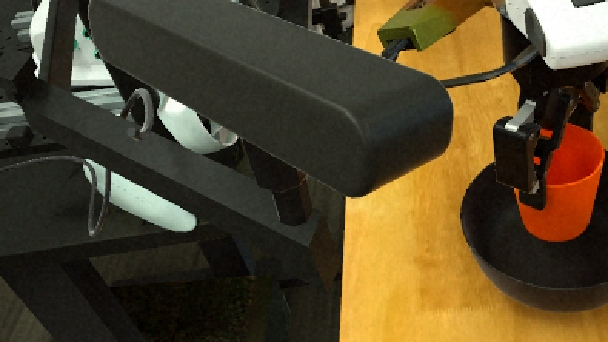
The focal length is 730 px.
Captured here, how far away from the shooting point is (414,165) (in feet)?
0.76

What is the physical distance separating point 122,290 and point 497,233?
1103 millimetres

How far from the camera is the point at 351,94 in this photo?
22.4 cm

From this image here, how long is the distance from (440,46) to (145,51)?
2.312ft

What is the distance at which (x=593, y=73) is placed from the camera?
492 mm

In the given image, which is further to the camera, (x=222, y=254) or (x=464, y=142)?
(x=222, y=254)

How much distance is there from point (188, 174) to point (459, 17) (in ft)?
0.77

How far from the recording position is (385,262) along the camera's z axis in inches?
28.13

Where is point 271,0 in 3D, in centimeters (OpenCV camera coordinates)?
(-4.4, -23.3, 99.8)

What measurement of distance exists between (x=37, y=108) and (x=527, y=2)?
0.973ft

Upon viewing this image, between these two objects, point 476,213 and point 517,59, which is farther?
point 476,213

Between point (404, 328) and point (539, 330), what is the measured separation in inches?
4.65

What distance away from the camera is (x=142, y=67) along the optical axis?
0.994ft

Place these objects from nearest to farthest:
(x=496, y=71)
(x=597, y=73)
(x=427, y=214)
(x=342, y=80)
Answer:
(x=342, y=80)
(x=496, y=71)
(x=597, y=73)
(x=427, y=214)

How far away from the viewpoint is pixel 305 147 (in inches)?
9.27

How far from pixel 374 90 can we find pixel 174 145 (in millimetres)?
186

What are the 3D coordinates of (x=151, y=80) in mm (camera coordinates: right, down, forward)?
(-62, -37, 301)

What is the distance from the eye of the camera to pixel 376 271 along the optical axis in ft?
2.33

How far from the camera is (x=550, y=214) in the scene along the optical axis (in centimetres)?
59.3

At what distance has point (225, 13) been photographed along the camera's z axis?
0.29m

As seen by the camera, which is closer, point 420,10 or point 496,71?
point 496,71

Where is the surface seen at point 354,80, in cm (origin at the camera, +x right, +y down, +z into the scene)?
(1.6, -2.9, 23.3)

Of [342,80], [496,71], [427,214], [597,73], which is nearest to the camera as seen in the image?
[342,80]
